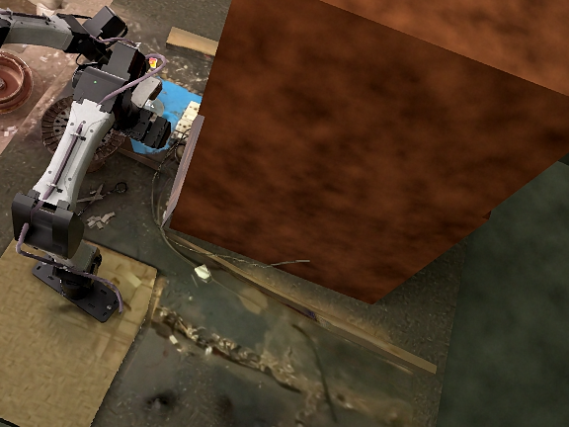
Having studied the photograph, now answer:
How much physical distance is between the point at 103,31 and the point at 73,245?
2.121 feet

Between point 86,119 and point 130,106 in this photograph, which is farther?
point 130,106

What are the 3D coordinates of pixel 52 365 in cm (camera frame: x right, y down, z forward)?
(-48.2, 31.4, 127.1)

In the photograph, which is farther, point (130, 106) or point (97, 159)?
point (97, 159)

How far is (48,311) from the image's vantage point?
1.32m

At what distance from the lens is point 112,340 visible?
1322mm

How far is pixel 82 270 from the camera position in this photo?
121.5 cm

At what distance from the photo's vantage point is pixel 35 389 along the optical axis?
1.24m

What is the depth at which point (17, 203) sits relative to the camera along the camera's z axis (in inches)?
36.59

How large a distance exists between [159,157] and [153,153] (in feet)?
0.06

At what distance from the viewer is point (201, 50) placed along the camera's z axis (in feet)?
5.66

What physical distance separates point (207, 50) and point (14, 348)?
3.068 feet

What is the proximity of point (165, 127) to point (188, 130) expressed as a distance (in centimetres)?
36.4

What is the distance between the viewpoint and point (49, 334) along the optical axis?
51.07 inches

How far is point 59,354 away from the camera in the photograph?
128.4cm

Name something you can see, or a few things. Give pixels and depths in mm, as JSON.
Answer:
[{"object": "wooden plank", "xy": [203, 50], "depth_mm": 1726}]

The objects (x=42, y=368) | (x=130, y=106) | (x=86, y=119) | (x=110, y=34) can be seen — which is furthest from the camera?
(x=110, y=34)

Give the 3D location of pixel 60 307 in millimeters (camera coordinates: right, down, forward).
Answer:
(-486, 204, 1328)
